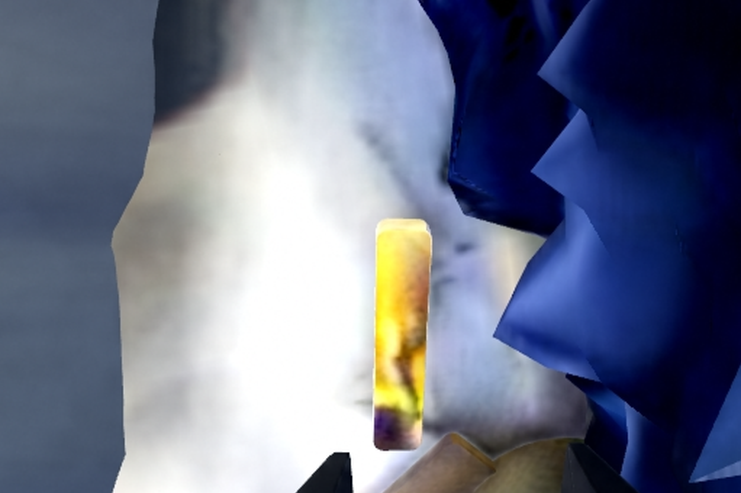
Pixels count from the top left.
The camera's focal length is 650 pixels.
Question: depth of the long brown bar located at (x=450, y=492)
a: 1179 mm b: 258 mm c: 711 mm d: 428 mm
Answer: b

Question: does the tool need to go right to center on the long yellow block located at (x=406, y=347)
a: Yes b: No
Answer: b

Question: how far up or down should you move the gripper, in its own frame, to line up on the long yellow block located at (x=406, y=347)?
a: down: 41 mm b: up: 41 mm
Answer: a

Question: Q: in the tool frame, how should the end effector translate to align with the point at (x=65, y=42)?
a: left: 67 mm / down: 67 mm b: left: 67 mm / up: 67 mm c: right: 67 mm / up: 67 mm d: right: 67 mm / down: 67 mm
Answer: b

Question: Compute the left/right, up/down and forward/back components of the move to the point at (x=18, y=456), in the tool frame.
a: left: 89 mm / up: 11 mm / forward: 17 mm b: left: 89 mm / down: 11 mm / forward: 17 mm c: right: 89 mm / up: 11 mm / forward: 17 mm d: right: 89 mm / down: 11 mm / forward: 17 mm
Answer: b

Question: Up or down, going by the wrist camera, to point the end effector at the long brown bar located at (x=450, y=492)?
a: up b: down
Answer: b

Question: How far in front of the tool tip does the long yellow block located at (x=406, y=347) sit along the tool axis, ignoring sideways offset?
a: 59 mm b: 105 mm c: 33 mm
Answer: b

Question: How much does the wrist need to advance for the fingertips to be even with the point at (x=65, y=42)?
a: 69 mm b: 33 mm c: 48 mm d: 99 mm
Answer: b

